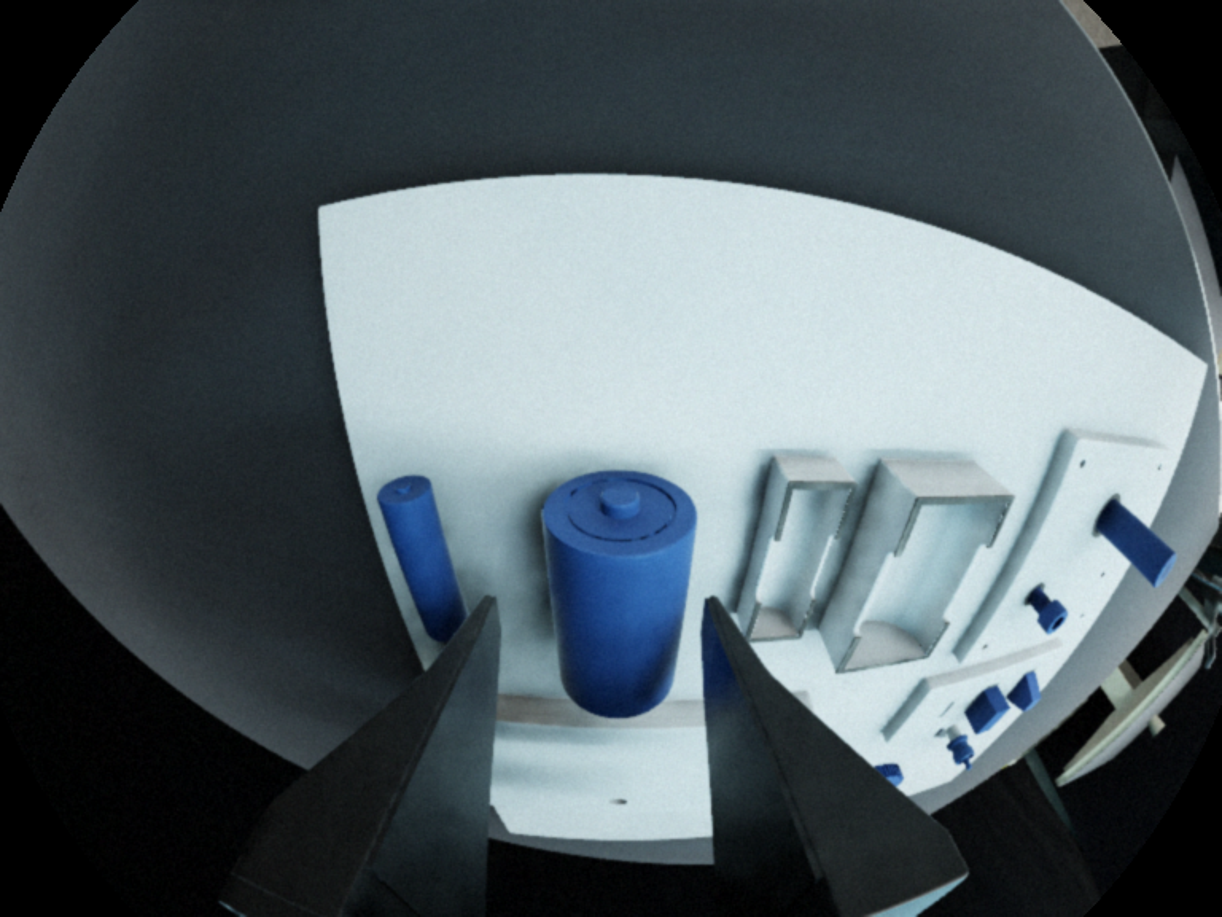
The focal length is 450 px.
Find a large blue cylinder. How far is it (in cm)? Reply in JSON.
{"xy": [621, 581], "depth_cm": 8.3}
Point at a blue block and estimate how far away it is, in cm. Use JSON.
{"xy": [982, 714], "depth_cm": 15.2}
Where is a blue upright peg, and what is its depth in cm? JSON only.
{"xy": [1114, 524], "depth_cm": 9.9}
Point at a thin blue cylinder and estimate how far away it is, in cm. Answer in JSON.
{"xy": [416, 530], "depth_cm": 10.3}
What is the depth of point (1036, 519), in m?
0.11
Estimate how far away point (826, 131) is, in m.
0.08
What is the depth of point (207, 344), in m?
0.10
